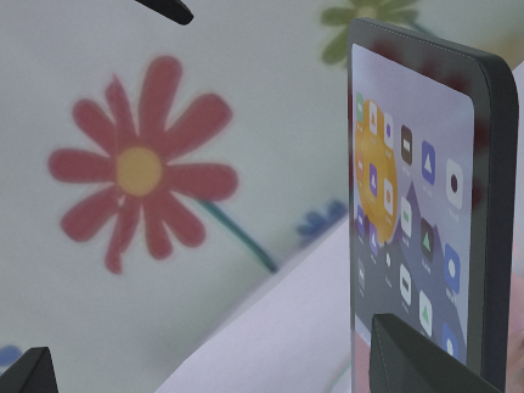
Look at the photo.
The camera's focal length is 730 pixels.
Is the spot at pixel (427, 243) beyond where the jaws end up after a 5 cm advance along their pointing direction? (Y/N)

Y

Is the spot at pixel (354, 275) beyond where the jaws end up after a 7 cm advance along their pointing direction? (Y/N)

Y

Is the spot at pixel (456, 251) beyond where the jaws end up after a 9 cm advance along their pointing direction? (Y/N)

N

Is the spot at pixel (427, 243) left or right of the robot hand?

right

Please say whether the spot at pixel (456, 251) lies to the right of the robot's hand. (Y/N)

Y

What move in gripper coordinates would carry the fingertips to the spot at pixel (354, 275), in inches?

right: 2.5 in / down: 4.1 in / forward: 6.3 in

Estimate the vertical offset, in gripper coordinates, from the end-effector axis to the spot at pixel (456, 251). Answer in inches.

down: 0.9 in

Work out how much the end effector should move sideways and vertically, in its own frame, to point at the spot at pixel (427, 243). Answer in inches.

right: 2.5 in / down: 1.4 in

